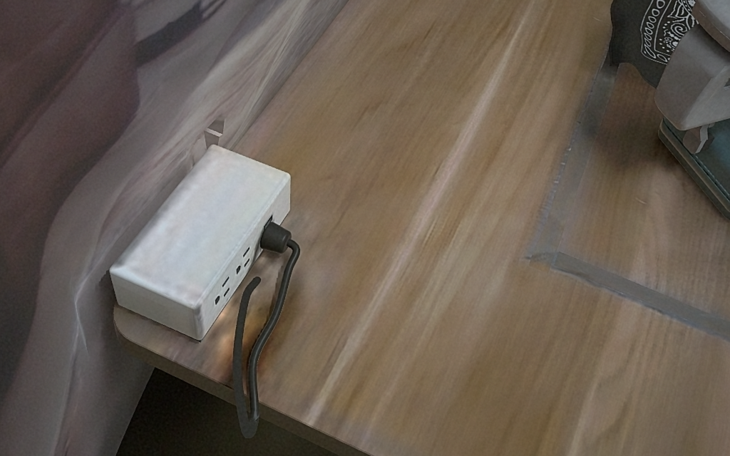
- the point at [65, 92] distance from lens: 44.0 cm
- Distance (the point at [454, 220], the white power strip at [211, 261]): 21.4 cm
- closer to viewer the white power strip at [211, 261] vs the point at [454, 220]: the white power strip at [211, 261]
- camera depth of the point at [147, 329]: 59.6 cm
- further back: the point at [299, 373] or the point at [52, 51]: the point at [299, 373]
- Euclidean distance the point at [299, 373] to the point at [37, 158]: 23.5 cm
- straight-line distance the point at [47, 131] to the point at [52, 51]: 5.2 cm
